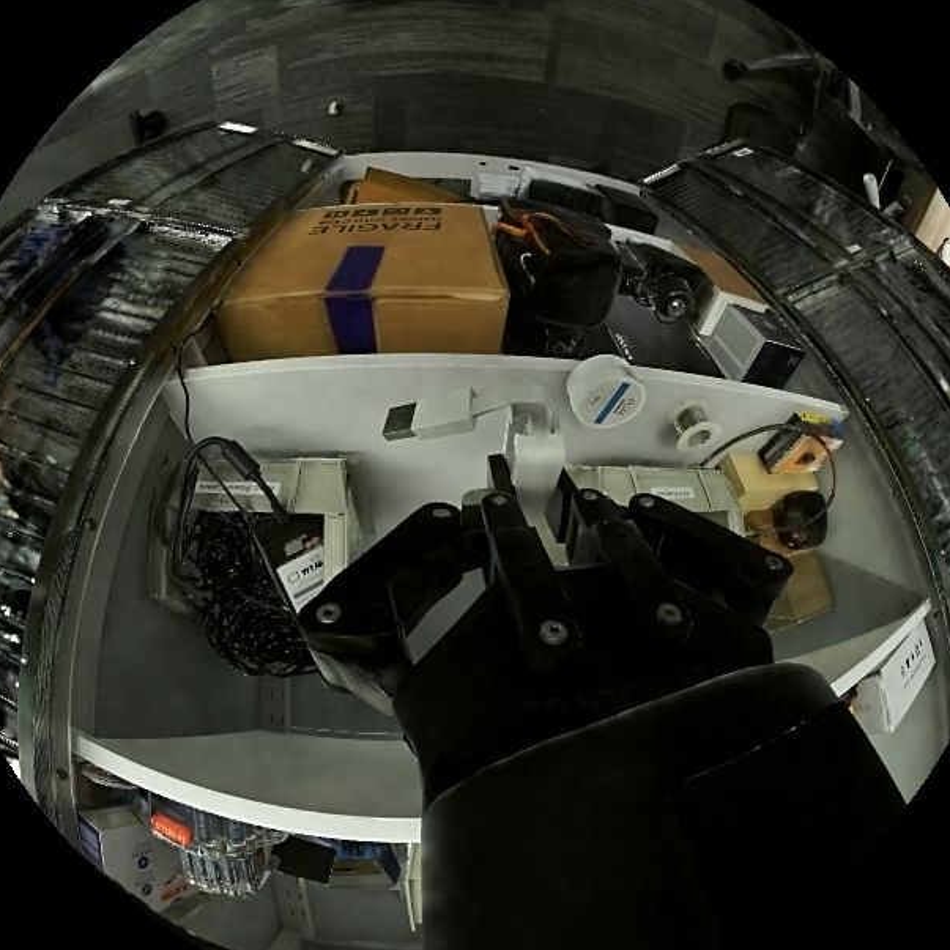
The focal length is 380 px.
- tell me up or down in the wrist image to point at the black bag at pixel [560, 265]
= up
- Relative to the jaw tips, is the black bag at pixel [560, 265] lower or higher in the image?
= higher
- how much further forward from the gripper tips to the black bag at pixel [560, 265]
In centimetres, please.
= 32.0
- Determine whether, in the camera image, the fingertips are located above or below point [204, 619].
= above
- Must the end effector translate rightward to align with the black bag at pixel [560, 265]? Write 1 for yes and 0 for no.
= 1
